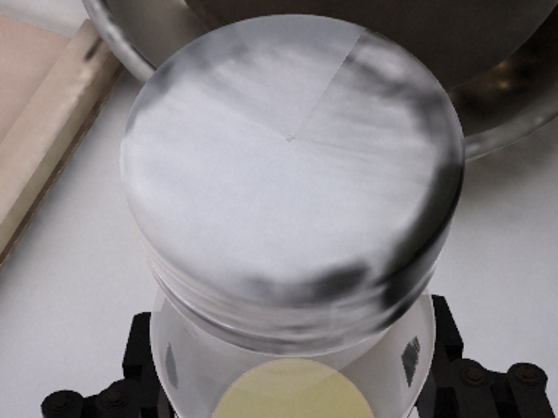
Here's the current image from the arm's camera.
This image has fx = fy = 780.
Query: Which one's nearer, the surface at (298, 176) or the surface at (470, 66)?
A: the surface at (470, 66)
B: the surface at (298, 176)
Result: B: the surface at (298, 176)
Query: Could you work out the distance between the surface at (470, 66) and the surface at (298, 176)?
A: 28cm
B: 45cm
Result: A: 28cm
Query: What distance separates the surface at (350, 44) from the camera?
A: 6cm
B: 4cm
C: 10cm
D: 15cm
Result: C: 10cm
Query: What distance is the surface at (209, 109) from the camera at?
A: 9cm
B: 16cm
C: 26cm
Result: A: 9cm
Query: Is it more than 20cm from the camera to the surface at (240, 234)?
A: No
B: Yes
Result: A: No
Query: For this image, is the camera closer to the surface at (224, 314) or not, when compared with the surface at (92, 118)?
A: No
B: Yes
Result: B: Yes
